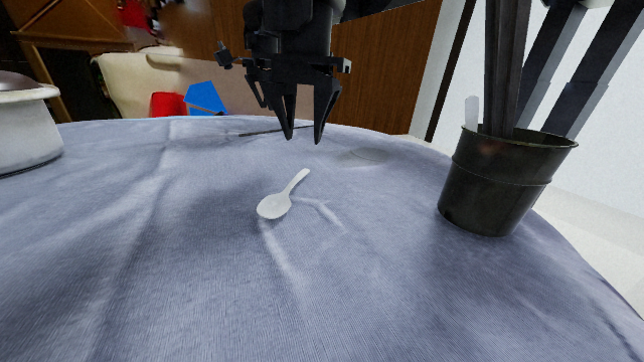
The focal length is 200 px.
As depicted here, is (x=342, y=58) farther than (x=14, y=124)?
No

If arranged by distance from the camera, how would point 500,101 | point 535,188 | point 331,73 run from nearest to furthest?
point 500,101
point 535,188
point 331,73

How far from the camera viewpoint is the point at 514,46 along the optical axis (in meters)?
0.130

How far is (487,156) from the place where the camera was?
0.189 meters

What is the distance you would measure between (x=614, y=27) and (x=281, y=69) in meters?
0.634

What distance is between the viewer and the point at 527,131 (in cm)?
22.3

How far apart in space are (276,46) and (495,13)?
1.362 ft

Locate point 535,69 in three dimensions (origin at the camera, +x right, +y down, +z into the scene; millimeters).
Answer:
(504, -262, 481)

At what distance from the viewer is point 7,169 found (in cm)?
25.9

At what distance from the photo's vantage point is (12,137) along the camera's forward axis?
258mm

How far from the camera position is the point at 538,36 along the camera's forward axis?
1.536 ft

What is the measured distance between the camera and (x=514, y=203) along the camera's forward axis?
0.194m

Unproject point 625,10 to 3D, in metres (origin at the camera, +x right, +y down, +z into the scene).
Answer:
(0.548, -0.308, 0.369)

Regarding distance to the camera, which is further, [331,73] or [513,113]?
[331,73]

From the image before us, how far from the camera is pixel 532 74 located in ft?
1.596

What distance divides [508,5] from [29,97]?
50.0cm

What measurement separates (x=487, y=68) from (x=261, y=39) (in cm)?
41.5
